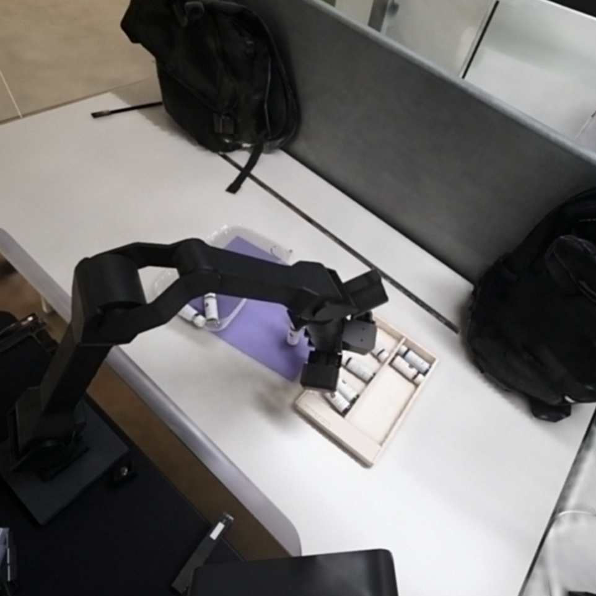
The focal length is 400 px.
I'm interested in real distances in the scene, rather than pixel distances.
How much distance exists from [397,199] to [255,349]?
562 mm

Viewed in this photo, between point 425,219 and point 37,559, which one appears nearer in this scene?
point 37,559

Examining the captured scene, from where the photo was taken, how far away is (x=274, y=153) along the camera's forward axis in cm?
124.8

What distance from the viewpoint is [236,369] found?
0.82 metres

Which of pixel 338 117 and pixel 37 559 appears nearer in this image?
pixel 37 559

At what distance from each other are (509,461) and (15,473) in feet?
2.80

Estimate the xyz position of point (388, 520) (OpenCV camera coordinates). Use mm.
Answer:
(159, 391, 680)

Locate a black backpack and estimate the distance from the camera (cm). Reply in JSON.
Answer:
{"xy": [578, 308], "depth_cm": 73.1}

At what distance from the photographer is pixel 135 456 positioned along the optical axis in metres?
0.67

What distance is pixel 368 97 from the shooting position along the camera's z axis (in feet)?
3.18

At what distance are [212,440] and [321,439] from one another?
0.20 m

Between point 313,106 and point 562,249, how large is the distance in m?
0.74

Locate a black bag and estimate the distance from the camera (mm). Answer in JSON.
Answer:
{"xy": [190, 56], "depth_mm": 1031}

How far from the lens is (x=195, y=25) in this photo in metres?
0.99

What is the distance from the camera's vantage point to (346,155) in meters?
1.11

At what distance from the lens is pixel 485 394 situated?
0.85 metres

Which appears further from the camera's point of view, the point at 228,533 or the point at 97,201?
the point at 228,533

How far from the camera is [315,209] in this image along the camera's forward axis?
3.693ft

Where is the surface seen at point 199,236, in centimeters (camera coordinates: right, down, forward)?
(-23.7, -14.8, 101.5)
